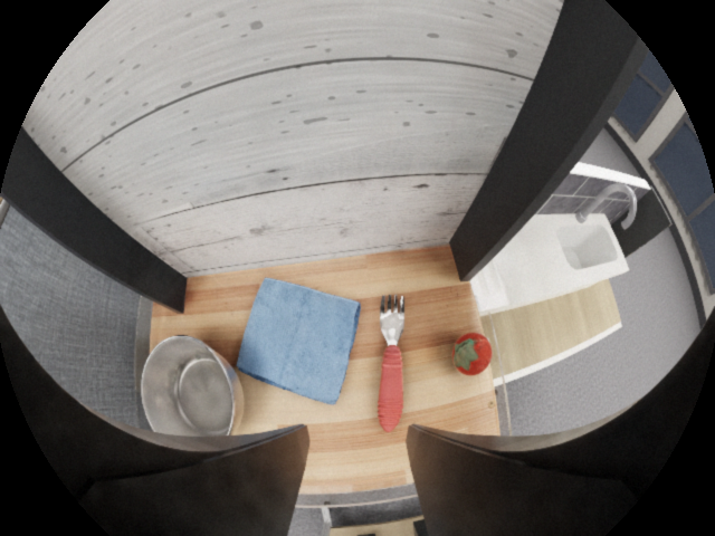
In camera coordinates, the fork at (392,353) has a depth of 22.3 cm.
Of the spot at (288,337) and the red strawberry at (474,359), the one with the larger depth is the spot at (288,337).
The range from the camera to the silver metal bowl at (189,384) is 21.6 cm.
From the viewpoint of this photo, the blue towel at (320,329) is 23.8 cm away.
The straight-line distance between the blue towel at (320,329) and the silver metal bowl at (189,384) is 16.8 cm.
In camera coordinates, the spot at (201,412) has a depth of 20.4 cm.
